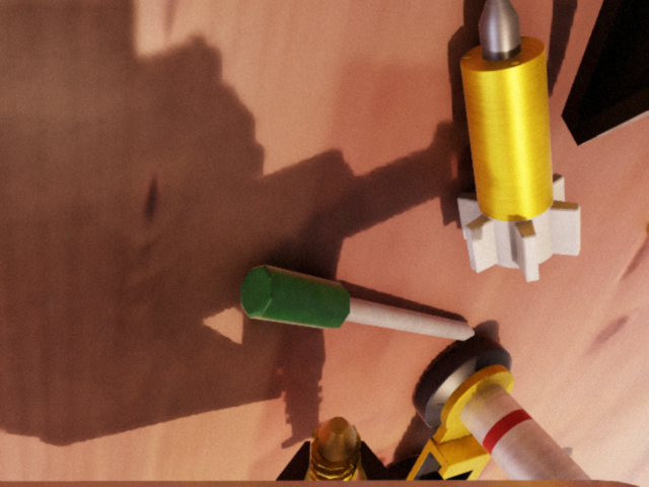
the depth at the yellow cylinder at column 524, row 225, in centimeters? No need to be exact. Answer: Its depth is about 14 cm.
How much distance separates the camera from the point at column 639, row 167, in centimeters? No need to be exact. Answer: I'd say 21 cm.
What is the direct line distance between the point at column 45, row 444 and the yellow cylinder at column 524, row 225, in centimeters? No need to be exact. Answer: That's roughly 14 cm.
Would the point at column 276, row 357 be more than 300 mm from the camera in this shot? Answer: no
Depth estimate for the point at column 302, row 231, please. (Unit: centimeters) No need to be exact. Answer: The camera is 14 cm from the point at column 302, row 231.
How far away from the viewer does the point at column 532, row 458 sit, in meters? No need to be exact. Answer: The point at column 532, row 458 sits about 0.19 m away.
